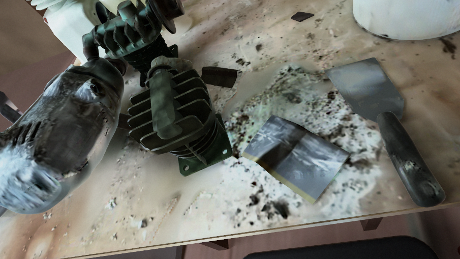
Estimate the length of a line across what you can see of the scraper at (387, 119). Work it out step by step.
Actual span ≈ 20.6 cm
Edges: (349, 63), (442, 201)
Apparent span = √((442 - 349)² + (201 - 63)²) = 166 px
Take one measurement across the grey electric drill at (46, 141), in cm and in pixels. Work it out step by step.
Actual span ≈ 10.9 cm
Edges: (21, 115), (84, 182)
Apparent span = √((84 - 21)² + (182 - 115)²) = 92 px
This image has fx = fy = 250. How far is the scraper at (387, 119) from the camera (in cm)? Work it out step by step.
Depth = focal length · actual span / apparent span = 250 · 20.6 / 166 = 31.0 cm
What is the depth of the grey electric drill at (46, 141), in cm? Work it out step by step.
Depth = focal length · actual span / apparent span = 250 · 10.9 / 92 = 29.6 cm
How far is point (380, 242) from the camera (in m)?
0.712
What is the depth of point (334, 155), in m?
0.299
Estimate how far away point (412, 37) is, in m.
0.353
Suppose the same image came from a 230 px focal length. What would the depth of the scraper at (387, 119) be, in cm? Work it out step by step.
Depth = focal length · actual span / apparent span = 230 · 20.6 / 166 = 28.5 cm
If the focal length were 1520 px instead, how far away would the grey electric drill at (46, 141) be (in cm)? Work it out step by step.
Depth = focal length · actual span / apparent span = 1520 · 10.9 / 92 = 180.1 cm
